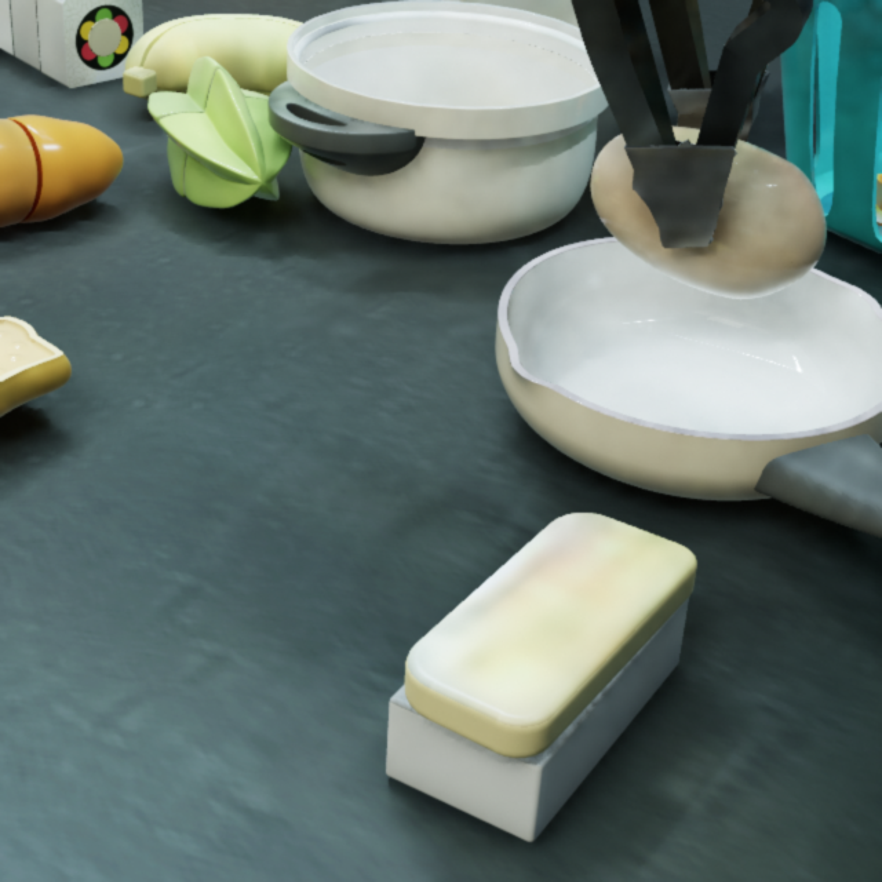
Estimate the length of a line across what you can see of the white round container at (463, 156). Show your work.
Real size ≈ 11.5 cm
Opposite edges: (267, 109), (596, 133)
Size in the image = √((596 - 267)² + (133 - 109)²) = 330 px
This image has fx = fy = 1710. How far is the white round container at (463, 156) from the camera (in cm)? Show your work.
Depth = focal length × real size / size in the image = 1710 × 11.5 / 330 = 59.6 cm
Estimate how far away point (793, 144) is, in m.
0.615
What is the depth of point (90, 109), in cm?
69.2
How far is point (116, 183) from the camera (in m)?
0.629
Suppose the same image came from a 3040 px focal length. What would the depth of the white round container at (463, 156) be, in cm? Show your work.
Depth = focal length × real size / size in the image = 3040 × 11.5 / 330 = 105.9 cm
